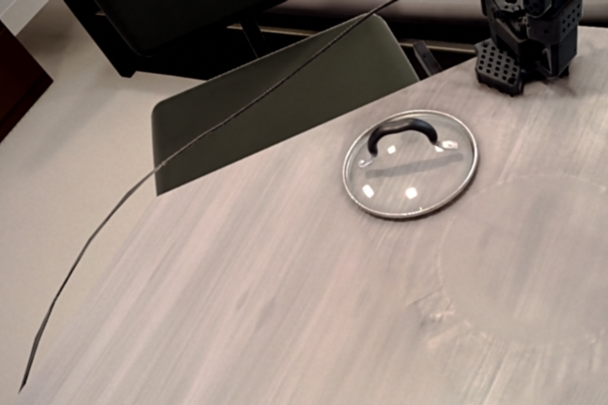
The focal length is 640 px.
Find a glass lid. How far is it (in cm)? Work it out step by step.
Location: (405, 161)
Opposite edges: (344, 185), (475, 142)
Size in pixels = √((475 − 344)² + (185 − 142)²) = 138 px
Real size ≈ 14.5 cm
Depth = focal length × real size / size in pixels = 640 × 14.5 / 138 = 67.2 cm
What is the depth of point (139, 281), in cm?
69.5
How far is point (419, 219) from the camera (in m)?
0.639
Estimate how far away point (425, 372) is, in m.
0.549
